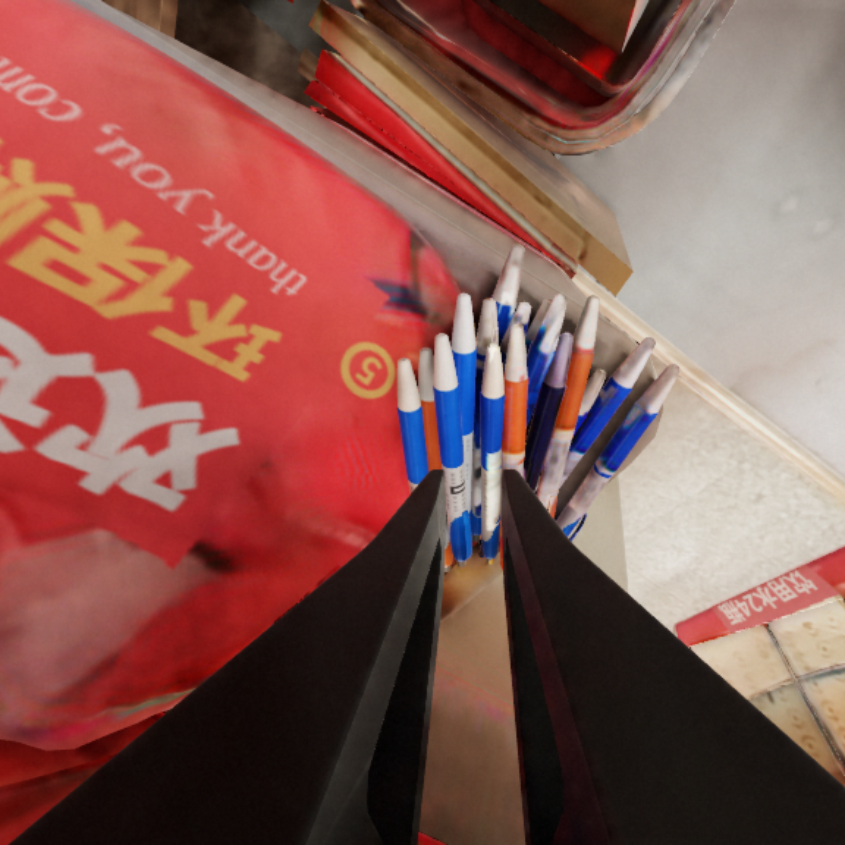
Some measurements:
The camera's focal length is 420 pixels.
fingertips to the blue pen at pixel column 448, row 429 ... 2.8 inches.
jaw tips to the spot at pixel column 220, row 467 forward along the gripper's pointing direction ... 1.0 inches.
the spot at pixel column 220, row 467 offset from gripper (L/R) ... Left: 3.0 inches.
